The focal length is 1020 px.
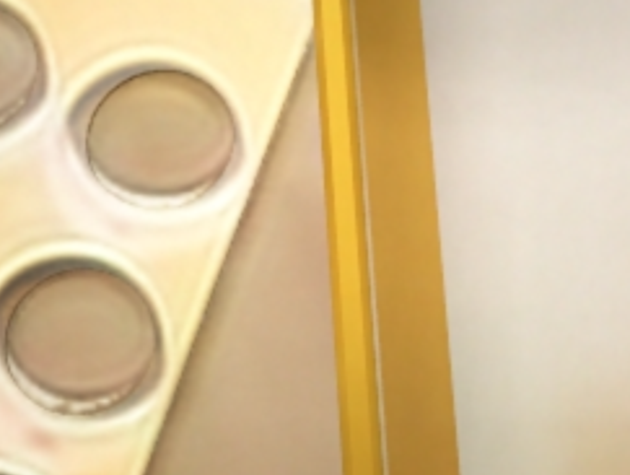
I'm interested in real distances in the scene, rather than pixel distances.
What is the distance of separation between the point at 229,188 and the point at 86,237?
0.123ft

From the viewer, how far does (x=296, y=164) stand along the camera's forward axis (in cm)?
25.3

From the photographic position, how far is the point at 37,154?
0.260 metres

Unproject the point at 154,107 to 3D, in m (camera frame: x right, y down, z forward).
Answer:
(-0.041, -0.033, 0.259)

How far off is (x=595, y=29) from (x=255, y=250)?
142 mm

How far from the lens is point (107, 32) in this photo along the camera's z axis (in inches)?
10.28

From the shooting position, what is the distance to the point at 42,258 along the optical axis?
0.256 m

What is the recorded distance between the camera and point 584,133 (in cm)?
11.9

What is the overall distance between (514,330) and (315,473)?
0.136 metres

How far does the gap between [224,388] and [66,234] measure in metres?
0.055

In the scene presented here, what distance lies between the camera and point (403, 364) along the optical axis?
117mm

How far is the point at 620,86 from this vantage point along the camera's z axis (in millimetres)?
120

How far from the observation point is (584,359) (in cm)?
11.6

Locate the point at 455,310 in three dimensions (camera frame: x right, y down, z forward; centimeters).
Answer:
(1.6, 0.8, 11.8)

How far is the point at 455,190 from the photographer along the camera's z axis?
120 mm

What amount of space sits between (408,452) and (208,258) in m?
0.142

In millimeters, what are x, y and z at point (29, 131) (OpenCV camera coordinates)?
(-72, -27, 260)

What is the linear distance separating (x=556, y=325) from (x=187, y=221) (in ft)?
0.491
